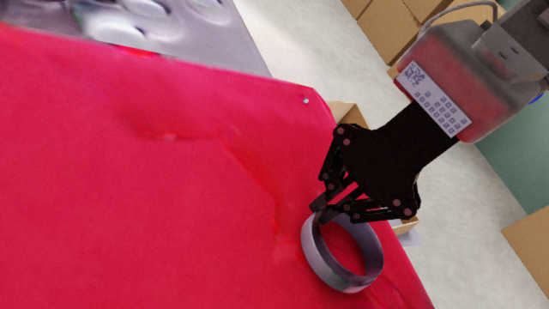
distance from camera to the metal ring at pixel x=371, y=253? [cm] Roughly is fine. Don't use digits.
Thirty-two centimetres
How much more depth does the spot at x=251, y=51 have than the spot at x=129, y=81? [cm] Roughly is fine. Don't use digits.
Eighteen centimetres
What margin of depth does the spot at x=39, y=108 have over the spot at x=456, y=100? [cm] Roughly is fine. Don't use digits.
Eleven centimetres
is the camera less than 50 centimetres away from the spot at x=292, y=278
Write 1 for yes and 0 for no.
1
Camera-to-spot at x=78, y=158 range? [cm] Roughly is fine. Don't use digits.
Twenty-five centimetres
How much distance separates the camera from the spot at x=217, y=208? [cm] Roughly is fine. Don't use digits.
Twenty-eight centimetres
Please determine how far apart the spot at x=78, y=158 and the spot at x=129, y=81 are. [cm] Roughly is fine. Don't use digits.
Ten centimetres
